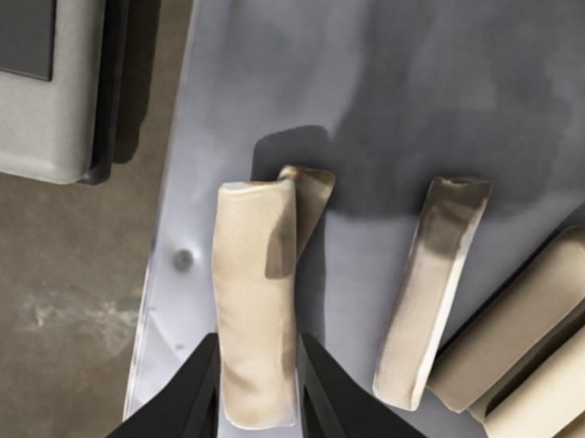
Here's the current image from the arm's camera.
Operator: I want to know how far the beige cylindrical roll at x=258, y=366 is from the camera.
Robot: around 155mm
Operator: Estimate the beige cylindrical roll at x=258, y=366's real width, not how big it looks in the image.
Robot: around 28mm
